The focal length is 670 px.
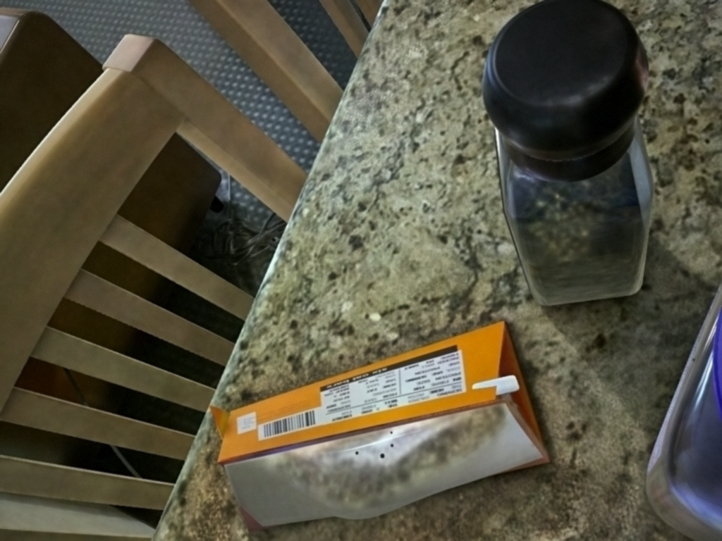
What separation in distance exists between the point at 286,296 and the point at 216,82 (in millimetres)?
1584

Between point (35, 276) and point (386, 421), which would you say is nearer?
point (386, 421)

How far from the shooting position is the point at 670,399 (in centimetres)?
32.4

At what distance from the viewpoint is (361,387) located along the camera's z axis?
13.86 inches

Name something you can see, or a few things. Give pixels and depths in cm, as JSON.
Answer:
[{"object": "wooden chair", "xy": [132, 95], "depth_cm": 43.7}, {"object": "orange package", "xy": [314, 457], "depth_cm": 31.8}]

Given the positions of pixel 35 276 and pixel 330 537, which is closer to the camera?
pixel 330 537

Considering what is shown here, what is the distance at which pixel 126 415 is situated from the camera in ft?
5.18

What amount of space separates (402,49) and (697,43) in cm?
18.0

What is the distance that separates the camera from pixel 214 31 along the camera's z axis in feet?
6.35

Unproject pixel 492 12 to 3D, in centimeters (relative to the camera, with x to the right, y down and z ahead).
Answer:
(8.6, -16.9, 43.9)

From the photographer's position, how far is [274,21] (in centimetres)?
52.2

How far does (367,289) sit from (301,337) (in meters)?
0.05

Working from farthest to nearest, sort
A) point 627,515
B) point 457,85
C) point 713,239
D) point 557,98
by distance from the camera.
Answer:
point 457,85, point 713,239, point 627,515, point 557,98

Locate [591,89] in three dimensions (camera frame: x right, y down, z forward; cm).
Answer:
(6.9, -5.4, 20.0)

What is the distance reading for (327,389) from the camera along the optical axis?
1.203 feet

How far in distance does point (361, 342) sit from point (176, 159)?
117.1cm

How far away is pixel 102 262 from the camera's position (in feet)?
4.38

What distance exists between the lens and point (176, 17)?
6.604 ft
